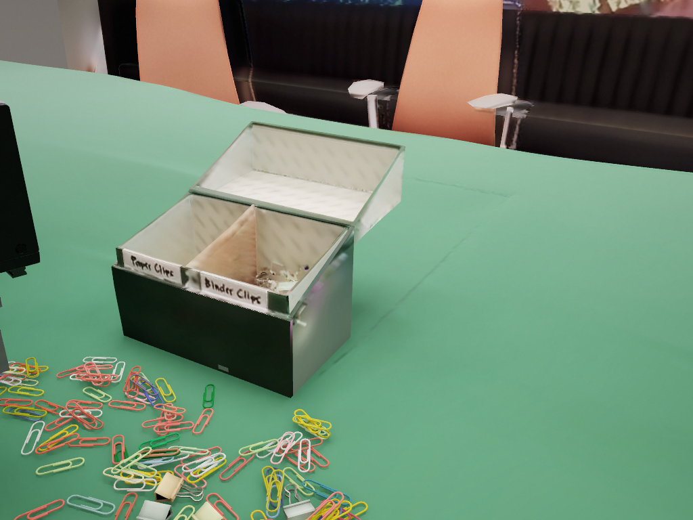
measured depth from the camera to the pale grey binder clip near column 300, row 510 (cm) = 33.7
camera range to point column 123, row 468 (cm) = 36.2
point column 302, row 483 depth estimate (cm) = 36.0
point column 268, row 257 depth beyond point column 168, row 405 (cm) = 10.3
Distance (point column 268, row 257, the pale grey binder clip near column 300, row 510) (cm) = 24.3
